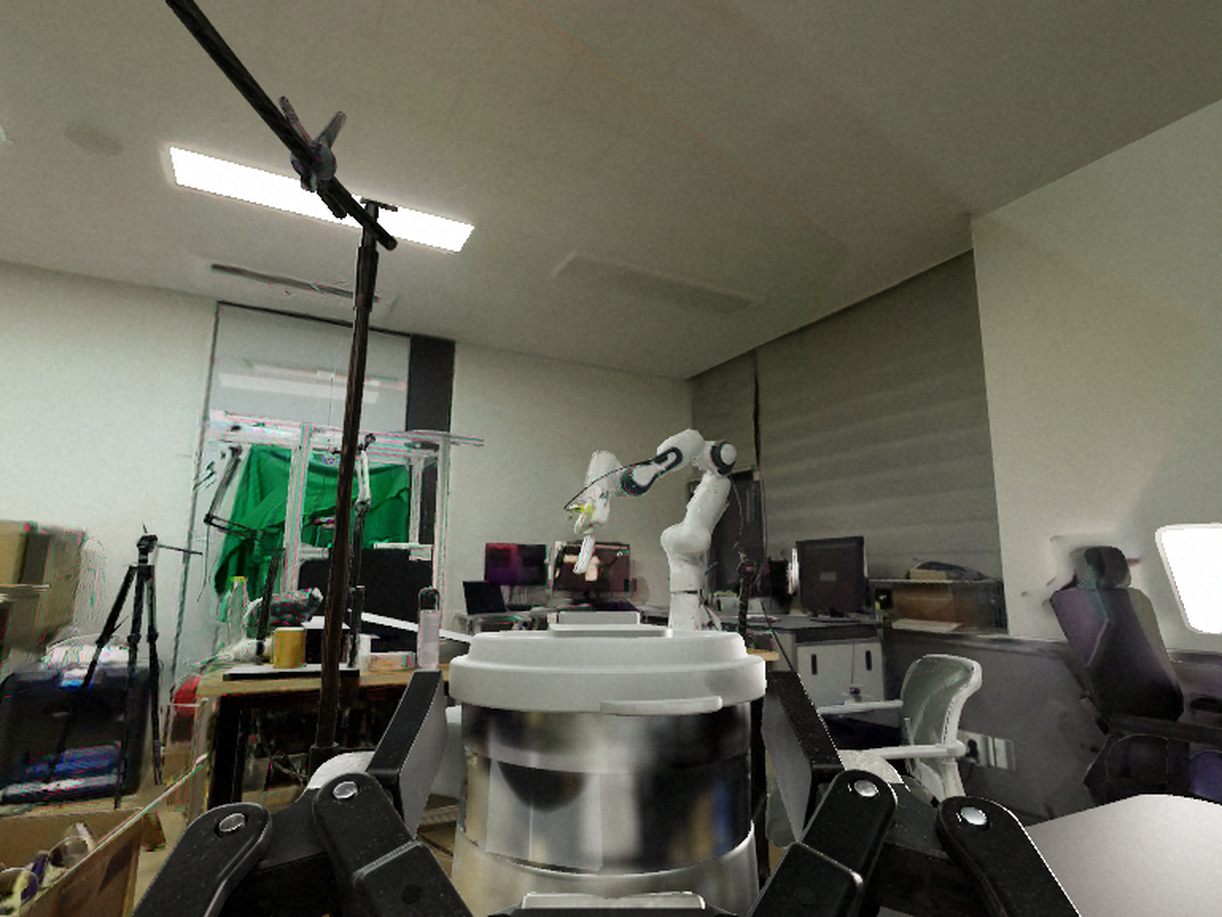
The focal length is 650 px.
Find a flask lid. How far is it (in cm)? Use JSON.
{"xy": [559, 675], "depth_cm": 14.3}
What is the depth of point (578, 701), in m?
0.14
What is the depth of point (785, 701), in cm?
15.2
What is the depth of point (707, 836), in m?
0.15
